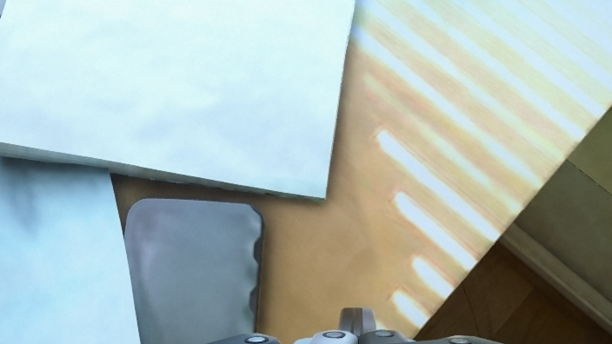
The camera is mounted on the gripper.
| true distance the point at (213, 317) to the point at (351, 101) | 123 mm |
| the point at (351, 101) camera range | 299 mm |
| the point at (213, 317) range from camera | 265 mm |
